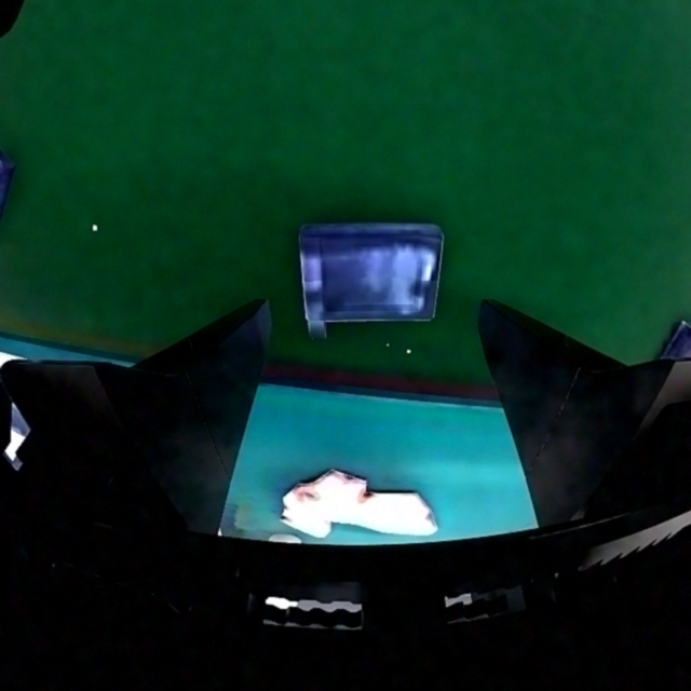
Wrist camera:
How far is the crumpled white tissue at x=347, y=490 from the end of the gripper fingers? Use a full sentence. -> Right now, the crumpled white tissue at x=347, y=490 is 0.132 m from the gripper tips.
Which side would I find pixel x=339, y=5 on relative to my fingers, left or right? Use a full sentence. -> Compared with the jaws, pixel x=339, y=5 is off to the left.
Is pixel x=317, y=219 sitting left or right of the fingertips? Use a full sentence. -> To reach pixel x=317, y=219, the hand has to go left.
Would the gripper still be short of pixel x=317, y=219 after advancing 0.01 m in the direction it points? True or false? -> True
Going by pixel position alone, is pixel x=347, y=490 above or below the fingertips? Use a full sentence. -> In the image, pixel x=347, y=490 is below the fingertips.
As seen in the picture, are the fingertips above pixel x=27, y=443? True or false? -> True.
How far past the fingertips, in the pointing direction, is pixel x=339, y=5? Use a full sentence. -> The along-axis distance from the fingertips to pixel x=339, y=5 works out to 0.020 m.
